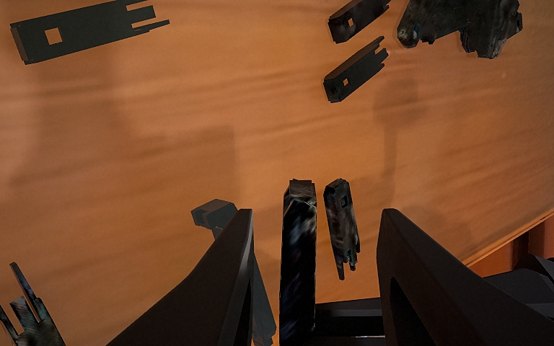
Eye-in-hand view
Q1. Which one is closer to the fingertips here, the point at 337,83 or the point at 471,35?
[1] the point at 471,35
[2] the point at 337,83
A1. [2]

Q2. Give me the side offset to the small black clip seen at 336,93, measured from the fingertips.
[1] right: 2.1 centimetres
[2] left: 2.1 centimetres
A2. [1]

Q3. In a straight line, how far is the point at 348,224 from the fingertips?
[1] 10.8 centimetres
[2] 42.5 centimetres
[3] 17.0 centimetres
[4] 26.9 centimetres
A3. [3]

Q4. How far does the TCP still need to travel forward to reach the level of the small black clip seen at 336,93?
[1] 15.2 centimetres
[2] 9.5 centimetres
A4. [1]

